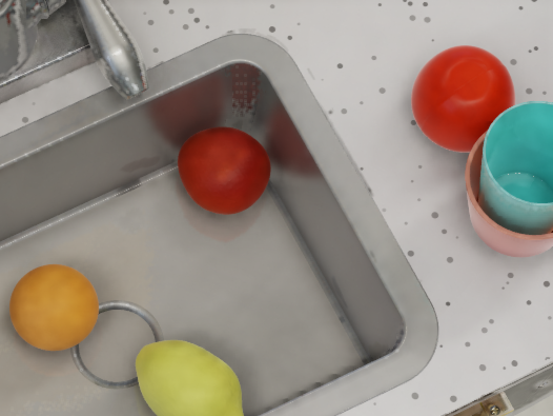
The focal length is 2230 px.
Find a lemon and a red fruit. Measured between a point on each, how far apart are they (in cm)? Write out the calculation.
Lemon: pixel (191, 391), depth ≈ 101.8 cm
Red fruit: pixel (242, 164), depth ≈ 105.7 cm
Gap in the image plane ≈ 10.9 cm
Depth gap = 105.7 − 101.8 = 3.9 cm
Straight-line distance = √(gap in the image plane² + depth gap²) = √(10.9² + 3.9²) = 11.6 cm
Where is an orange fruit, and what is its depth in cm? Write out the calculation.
Pixel: (68, 311)
Edge pixels: (9, 307), (98, 307)
Apparent size = 98 − 9 = 89 px
Real size ≈ 4.1 cm
Depth = focal length × real size ÷ apparent size = 2230 × 4.1 ÷ 89 = 102.7 cm
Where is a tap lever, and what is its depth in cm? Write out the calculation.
Pixel: (104, 36)
Edge pixels: (92, 54), (131, 34)
Apparent size = √((131 − 92)² + (54 − 34)²) = 44 px
Real size ≈ 2.0 cm
Depth = focal length × real size ÷ apparent size = 2230 × 2.0 ÷ 44 = 101.4 cm
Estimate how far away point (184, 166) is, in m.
1.069
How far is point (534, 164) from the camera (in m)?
1.010
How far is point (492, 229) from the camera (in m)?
0.976
